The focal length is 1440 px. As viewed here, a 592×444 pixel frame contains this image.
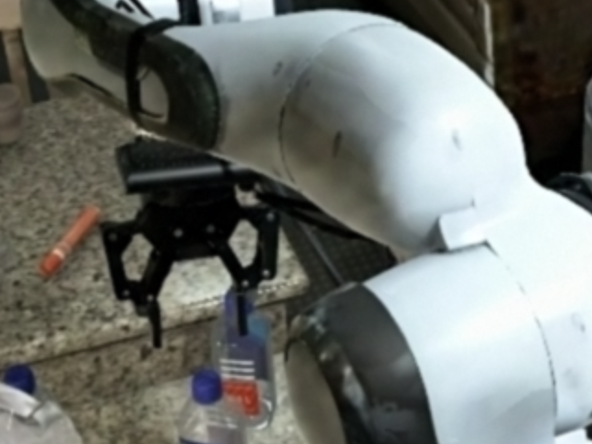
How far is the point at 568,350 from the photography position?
0.68 metres

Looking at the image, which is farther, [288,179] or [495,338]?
[288,179]

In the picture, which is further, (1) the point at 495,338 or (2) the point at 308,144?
(2) the point at 308,144

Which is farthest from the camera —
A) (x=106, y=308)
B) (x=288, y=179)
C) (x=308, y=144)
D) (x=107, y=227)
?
(x=106, y=308)

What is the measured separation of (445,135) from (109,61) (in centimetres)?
26.9

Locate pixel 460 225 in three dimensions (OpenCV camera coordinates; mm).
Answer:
(80, 2, 703)

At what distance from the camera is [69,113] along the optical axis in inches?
77.05

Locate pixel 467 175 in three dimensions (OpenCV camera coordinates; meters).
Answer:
(0.083, -0.022, 0.697)

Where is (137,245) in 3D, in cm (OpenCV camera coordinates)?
(-18.7, 2.8, 172.7)

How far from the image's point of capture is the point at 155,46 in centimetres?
83.7

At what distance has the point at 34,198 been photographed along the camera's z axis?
1.81 meters

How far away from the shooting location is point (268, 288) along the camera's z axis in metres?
1.66

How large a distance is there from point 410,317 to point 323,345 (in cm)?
4.2

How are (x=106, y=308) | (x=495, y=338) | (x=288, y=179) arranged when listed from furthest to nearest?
1. (x=106, y=308)
2. (x=288, y=179)
3. (x=495, y=338)

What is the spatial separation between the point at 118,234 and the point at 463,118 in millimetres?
480

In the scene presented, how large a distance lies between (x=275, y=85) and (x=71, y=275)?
95.1cm

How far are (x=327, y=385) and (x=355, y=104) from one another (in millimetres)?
146

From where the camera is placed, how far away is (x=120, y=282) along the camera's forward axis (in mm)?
1131

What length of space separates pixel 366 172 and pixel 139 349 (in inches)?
39.22

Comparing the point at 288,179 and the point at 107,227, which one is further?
the point at 107,227

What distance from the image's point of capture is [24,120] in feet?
6.39

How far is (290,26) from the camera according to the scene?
0.80 m

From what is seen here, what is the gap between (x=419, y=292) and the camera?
679 millimetres
